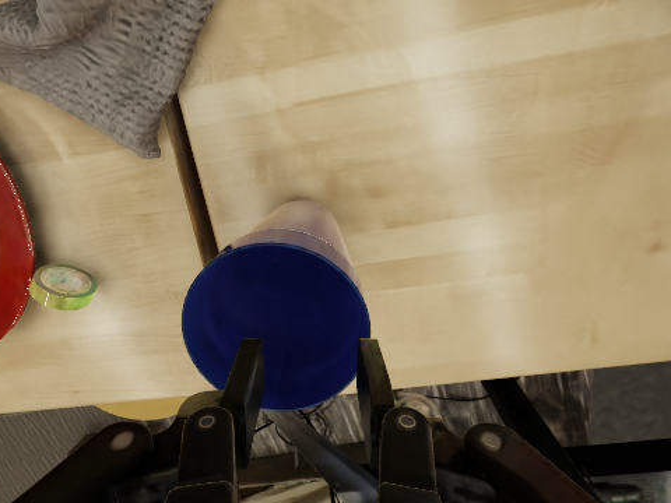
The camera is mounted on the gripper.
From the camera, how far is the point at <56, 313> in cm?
~34.0 centimetres.
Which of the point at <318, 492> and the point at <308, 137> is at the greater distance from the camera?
The point at <318, 492>.
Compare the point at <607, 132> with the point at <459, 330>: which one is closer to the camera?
The point at <607, 132>.
